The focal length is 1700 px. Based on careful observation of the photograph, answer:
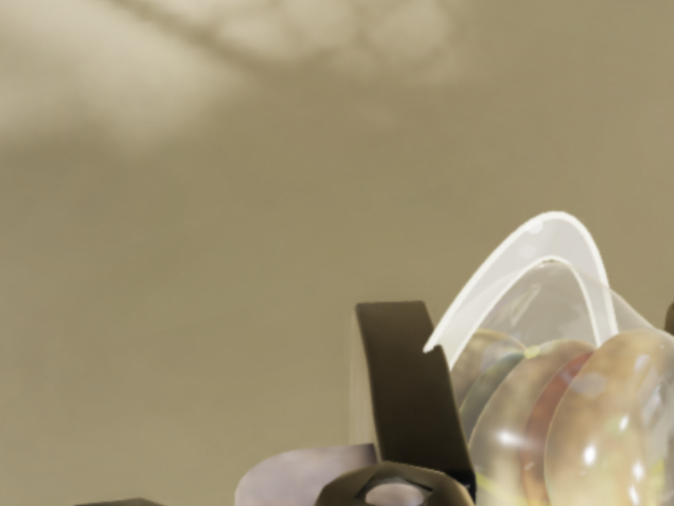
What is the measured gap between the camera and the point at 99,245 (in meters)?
0.26

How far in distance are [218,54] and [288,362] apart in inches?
2.00

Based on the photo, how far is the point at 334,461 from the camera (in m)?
0.14

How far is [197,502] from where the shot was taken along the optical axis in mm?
276

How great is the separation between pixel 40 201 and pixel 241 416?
1.86 inches

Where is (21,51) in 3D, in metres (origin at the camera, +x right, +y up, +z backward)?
(-0.046, 0.029, -0.247)

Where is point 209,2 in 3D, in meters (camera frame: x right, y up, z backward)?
(-0.018, 0.036, -0.244)

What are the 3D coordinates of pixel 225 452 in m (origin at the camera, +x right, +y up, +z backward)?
(-0.018, -0.032, -0.273)

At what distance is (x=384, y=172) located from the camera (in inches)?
10.04

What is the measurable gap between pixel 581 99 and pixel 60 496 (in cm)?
10.5

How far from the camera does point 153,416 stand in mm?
270

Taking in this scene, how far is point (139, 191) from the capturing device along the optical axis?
0.26m

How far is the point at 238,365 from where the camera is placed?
0.875 feet

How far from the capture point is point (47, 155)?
25.3 centimetres

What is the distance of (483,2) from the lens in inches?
9.67
